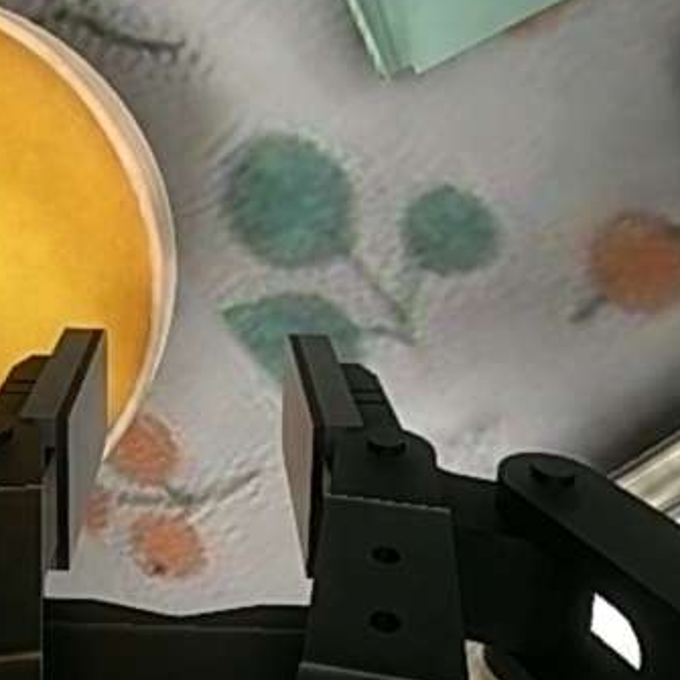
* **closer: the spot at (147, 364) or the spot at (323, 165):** spot at (147, 364)
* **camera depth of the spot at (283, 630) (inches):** 3
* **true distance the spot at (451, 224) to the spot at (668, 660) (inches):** 5
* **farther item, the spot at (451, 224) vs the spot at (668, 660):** spot at (451, 224)
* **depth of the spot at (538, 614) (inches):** 4
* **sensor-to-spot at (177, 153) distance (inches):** 9
